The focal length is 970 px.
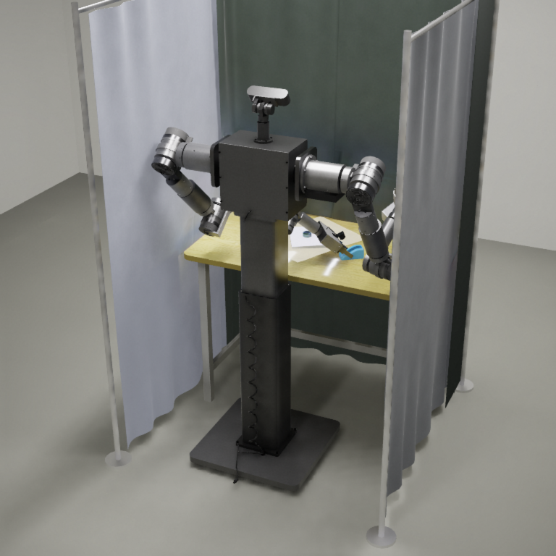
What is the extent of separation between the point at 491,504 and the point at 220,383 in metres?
1.387

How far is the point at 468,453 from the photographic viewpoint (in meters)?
3.977

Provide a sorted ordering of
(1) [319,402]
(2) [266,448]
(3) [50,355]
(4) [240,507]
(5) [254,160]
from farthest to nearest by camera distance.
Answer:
(3) [50,355]
(1) [319,402]
(2) [266,448]
(4) [240,507]
(5) [254,160]

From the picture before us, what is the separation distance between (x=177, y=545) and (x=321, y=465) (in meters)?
0.715

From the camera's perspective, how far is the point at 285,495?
12.278 feet

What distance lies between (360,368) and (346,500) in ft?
3.218

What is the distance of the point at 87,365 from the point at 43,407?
1.274 ft

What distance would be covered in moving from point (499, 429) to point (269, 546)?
1215 millimetres

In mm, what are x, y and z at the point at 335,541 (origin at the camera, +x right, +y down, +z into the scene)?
(209, 956, 3509)

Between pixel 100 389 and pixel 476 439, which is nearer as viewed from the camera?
pixel 476 439

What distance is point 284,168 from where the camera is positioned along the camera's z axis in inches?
131.90

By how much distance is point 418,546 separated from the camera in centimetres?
348.2

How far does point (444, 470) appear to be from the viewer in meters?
3.879

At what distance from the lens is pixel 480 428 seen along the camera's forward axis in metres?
4.138

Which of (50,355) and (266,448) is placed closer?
(266,448)

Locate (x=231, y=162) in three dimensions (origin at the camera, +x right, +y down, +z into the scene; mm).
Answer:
(-166, -410, 3433)

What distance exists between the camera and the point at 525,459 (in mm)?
3940

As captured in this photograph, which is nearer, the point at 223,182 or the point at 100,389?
the point at 223,182

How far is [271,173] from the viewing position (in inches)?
133.09

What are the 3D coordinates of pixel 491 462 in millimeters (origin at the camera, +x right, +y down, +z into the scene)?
(866, 748, 3924)

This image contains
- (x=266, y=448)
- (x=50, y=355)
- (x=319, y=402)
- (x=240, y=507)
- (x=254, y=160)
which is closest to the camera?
(x=254, y=160)

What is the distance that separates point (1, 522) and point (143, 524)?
0.536 m

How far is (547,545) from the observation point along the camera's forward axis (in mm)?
3481
